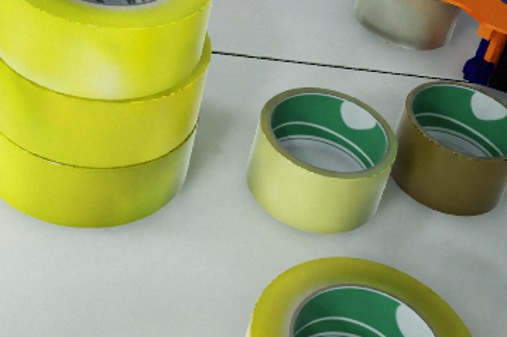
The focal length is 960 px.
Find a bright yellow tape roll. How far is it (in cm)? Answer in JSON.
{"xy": [89, 198], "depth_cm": 55.2}
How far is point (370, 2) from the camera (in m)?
0.807
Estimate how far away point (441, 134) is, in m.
0.711
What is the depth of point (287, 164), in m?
0.584
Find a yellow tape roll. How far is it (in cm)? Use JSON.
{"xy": [62, 140], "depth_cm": 53.0}
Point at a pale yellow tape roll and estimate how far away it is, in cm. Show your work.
Location: (302, 123)
Edge pixels: (254, 138), (386, 182)
Apparent size = sqrt((386 - 254)**2 + (182 - 138)**2) = 139 px
True size ~ 8.7 cm
Distance = focal length * true size / apparent size = 960 * 8.7 / 139 = 60.1 cm
